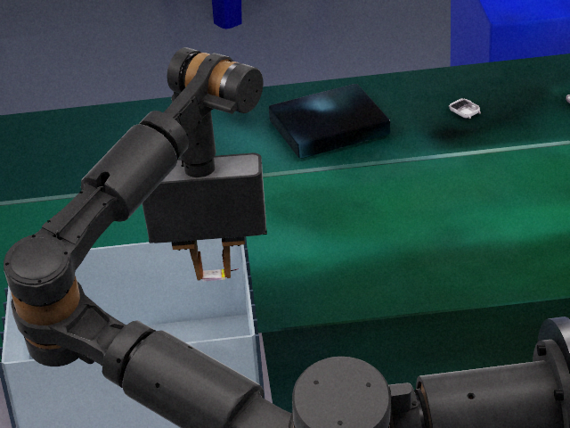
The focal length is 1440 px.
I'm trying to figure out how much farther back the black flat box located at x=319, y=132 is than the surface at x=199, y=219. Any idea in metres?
~0.58 m
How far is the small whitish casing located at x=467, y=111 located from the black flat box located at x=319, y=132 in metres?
~0.25 m
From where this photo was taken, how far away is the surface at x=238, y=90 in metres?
~1.53 m
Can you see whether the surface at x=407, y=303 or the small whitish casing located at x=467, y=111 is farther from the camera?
the small whitish casing located at x=467, y=111
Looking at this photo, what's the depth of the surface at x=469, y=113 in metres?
~2.32 m
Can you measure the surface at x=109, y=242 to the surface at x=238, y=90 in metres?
~0.64 m
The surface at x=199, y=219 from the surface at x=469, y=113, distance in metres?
~0.77 m
